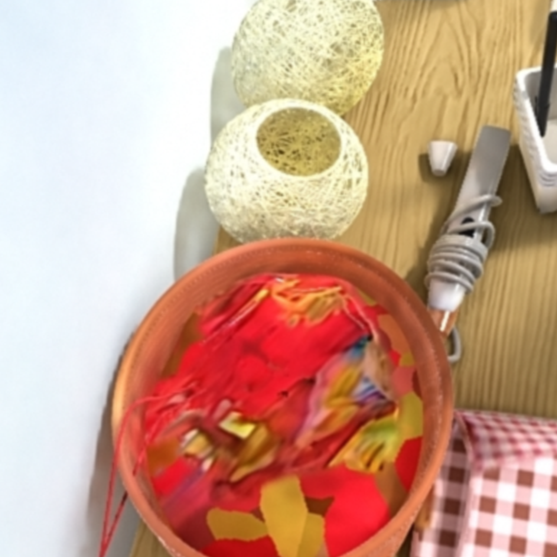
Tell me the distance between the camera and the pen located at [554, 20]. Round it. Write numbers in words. Twenty-three inches
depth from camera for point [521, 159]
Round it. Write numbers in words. Twenty-nine inches
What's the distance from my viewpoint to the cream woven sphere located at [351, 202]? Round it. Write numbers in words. Twenty-five inches
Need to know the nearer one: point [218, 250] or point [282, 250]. Point [282, 250]
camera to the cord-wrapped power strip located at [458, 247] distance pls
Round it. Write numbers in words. Twenty-six inches
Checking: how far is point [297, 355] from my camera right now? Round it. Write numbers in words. Twenty-three inches
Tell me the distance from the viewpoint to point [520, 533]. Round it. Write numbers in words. Twenty-one inches
